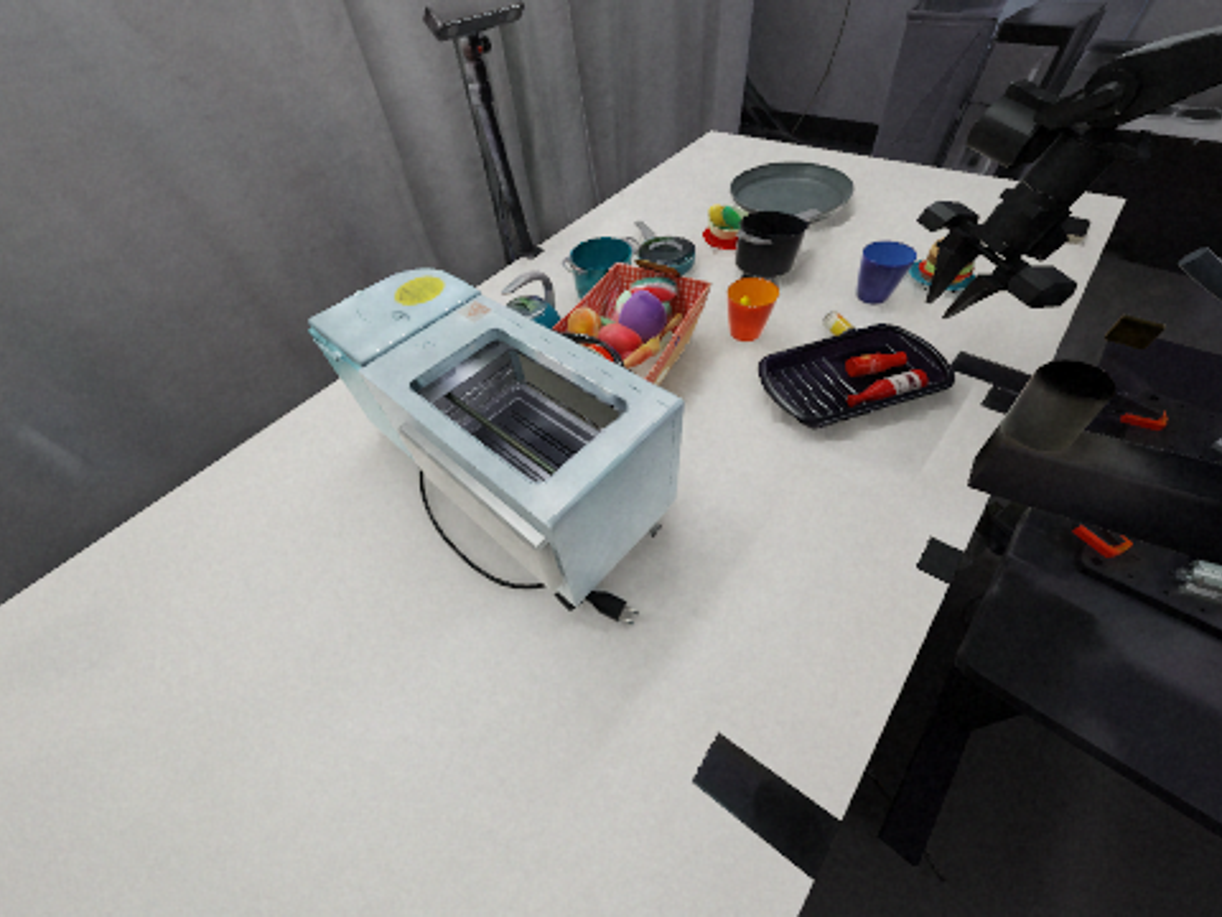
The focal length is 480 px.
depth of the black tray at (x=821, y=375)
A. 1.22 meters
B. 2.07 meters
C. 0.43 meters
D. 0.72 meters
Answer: D
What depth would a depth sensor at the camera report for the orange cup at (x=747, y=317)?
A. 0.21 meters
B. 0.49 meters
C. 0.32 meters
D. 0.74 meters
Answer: D
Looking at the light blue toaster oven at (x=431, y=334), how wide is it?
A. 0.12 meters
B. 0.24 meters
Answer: B
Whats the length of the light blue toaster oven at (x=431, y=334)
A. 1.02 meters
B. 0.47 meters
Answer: B
